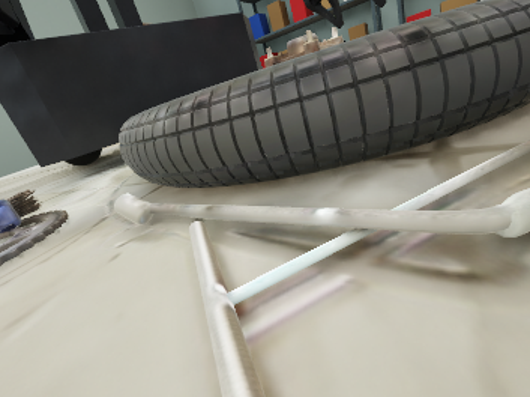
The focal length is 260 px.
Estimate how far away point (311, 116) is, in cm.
16.2
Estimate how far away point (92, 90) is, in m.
0.52
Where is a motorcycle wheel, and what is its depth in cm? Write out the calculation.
Pixel: (280, 137)
Opposite edges: (350, 40), (385, 155)
Size in pixels = sqrt((385 - 350)^2 + (155 - 40)^2) = 120 px
Real size ≈ 7.7 cm
Depth = focal length * real size / size in pixels = 260 * 7.7 / 120 = 16.7 cm
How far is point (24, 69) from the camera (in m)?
0.46
